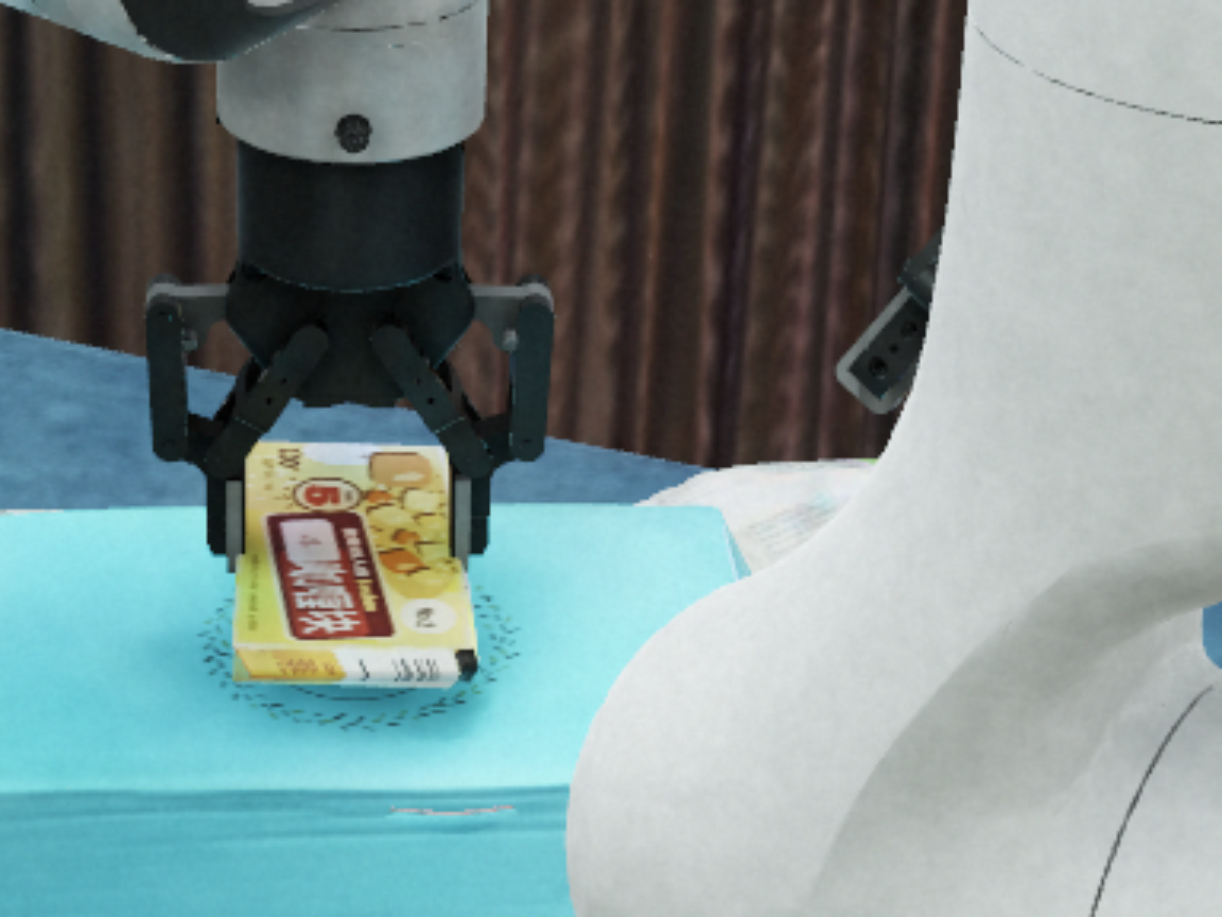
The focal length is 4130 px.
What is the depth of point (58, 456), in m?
1.796
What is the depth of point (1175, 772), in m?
0.788
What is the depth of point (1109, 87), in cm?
70.6
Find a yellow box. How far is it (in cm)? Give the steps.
Pixel: (310, 597)
Opposite edges: (235, 565), (461, 565)
Apparent size = 461 - 235 = 226 px
Physical size ≈ 7.7 cm
Distance from the camera = focal length · physical size / apparent size = 4130 · 7.7 / 226 = 140.7 cm
